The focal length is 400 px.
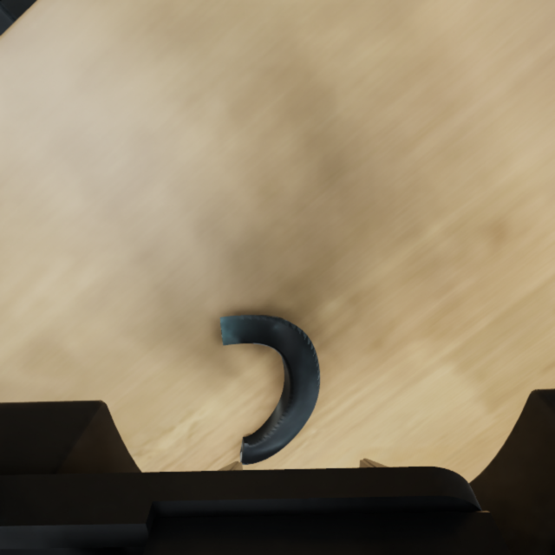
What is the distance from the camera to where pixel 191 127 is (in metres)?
0.142

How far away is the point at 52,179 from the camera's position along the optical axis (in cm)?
13.9

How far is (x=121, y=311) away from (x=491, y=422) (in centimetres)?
23.0

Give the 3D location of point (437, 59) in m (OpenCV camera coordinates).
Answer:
(0.060, -0.082, 0.152)

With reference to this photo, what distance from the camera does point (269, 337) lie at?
0.581 ft

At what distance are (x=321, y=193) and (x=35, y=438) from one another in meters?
0.138

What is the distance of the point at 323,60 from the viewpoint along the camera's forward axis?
5.63 inches

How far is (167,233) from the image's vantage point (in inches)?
6.15

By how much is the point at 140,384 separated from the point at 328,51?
0.156 meters

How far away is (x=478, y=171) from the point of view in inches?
6.95

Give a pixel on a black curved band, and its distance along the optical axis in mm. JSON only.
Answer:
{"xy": [296, 372], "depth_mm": 184}

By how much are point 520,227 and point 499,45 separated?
0.270 ft

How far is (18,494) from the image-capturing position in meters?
0.036

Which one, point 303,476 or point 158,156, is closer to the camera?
point 303,476

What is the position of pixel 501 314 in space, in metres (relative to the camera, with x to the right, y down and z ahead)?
(0.120, 0.020, 0.216)

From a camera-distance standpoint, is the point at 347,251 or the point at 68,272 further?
the point at 347,251

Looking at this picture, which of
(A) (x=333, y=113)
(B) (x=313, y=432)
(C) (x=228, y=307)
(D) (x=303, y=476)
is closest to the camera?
(D) (x=303, y=476)

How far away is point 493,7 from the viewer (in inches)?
5.87
